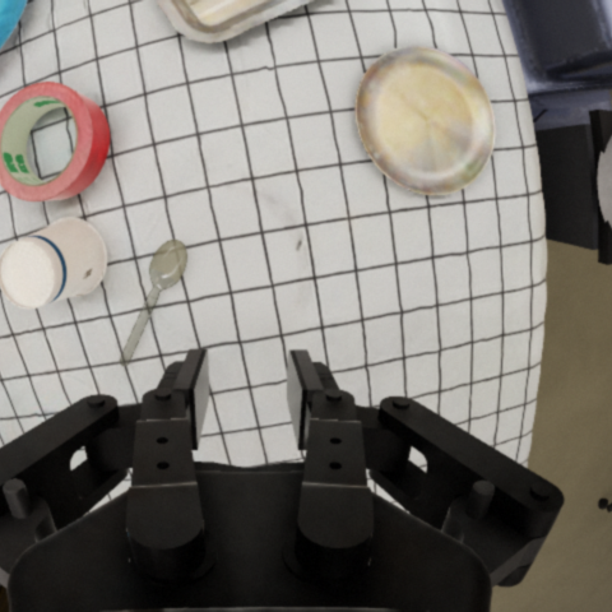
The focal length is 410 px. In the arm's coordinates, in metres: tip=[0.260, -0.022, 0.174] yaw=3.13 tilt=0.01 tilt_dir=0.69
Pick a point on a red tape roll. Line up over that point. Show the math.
Red tape roll: pixel (96, 134)
Where the gripper would land: (250, 272)
Offset right in the picture: about -0.122 m
Offset up in the picture: about 0.118 m
Picture right, in the arm's axes = (cos(yaw), sin(yaw)) = (cos(3.13), sin(3.13)) = (-1.000, 0.012)
Picture up, in the arm's axes = (-sin(yaw), cos(yaw)) = (-0.012, -1.000)
Move = offset right * picture right + offset up * picture up = -0.122 * (-1.000, 0.012) + 0.118 * (-0.012, -1.000) = (0.121, -0.119) m
Target = tip + move = (0.260, -0.022) + (0.121, -0.119) = (0.381, -0.141) m
Distance to move = sqrt(0.121^2 + (-0.119)^2) = 0.170 m
Lined up already (within 0.02 m)? 0.170 >= 0.02, so no
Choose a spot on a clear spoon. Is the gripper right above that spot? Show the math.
Clear spoon: pixel (171, 265)
Where the gripper would land: (250, 272)
Offset right in the picture: about -0.068 m
Offset up in the picture: about 0.005 m
Picture right, in the arm's axes = (cos(yaw), sin(yaw)) = (cos(3.13), sin(3.13)) = (-1.000, 0.012)
Picture up, in the arm's axes = (-sin(yaw), cos(yaw)) = (-0.012, -1.000)
Move = offset right * picture right + offset up * picture up = -0.068 * (-1.000, 0.012) + 0.005 * (-0.012, -1.000) = (0.068, -0.006) m
Target = tip + move = (0.260, -0.022) + (0.068, -0.006) = (0.328, -0.028) m
Distance to move = sqrt(0.068^2 + (-0.006)^2) = 0.068 m
Lined up (within 0.02 m)? 0.068 >= 0.02, so no
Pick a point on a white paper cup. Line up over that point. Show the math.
White paper cup: pixel (54, 254)
Where the gripper would land: (250, 272)
Offset right in the picture: about -0.142 m
Offset up in the picture: about 0.027 m
Picture right, in the arm's axes = (cos(yaw), sin(yaw)) = (cos(3.13), sin(3.13)) = (-1.000, 0.012)
Picture up, in the arm's axes = (-sin(yaw), cos(yaw)) = (-0.012, -1.000)
Move = offset right * picture right + offset up * picture up = -0.142 * (-1.000, 0.012) + 0.027 * (-0.012, -1.000) = (0.142, -0.029) m
Target = tip + move = (0.260, -0.022) + (0.142, -0.029) = (0.402, -0.051) m
Distance to move = sqrt(0.142^2 + (-0.029)^2) = 0.145 m
Lined up already (within 0.02 m)? 0.145 >= 0.02, so no
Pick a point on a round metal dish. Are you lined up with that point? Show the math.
Round metal dish: pixel (432, 148)
Where the gripper would land: (250, 272)
Offset right in the picture: about 0.159 m
Offset up in the picture: about 0.118 m
Picture right, in the arm's axes = (cos(yaw), sin(yaw)) = (cos(3.13), sin(3.13)) = (-1.000, 0.012)
Picture up, in the arm's axes = (-sin(yaw), cos(yaw)) = (-0.012, -1.000)
Move = offset right * picture right + offset up * picture up = 0.159 * (-1.000, 0.012) + 0.118 * (-0.012, -1.000) = (-0.160, -0.116) m
Target = tip + move = (0.260, -0.022) + (-0.160, -0.116) = (0.100, -0.138) m
Distance to move = sqrt((-0.160)^2 + (-0.116)^2) = 0.198 m
Lined up (within 0.02 m)? 0.198 >= 0.02, so no
